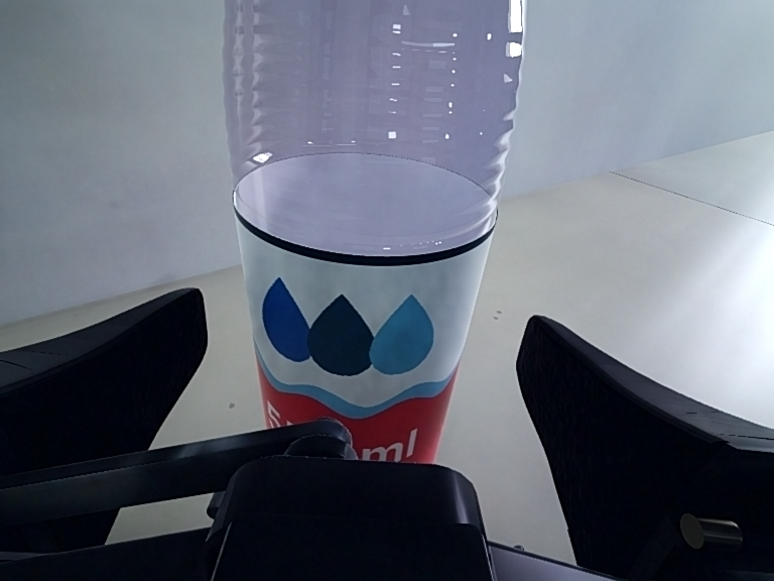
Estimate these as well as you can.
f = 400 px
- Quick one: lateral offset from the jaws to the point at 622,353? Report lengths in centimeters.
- Right by 16.0 centimeters
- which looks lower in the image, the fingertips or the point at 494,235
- The fingertips
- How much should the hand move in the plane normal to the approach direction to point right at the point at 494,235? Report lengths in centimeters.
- Right by 11.1 centimeters, down by 6.0 centimeters
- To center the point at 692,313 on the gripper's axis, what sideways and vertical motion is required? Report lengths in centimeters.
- Right by 24.0 centimeters, down by 8.6 centimeters
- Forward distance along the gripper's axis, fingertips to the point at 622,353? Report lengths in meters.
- Approximately 0.106 meters
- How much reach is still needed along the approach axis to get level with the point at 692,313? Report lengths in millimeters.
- Approximately 157 millimeters
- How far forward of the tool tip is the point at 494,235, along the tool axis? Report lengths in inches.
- Approximately 10.4 inches
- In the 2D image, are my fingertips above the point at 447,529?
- Yes
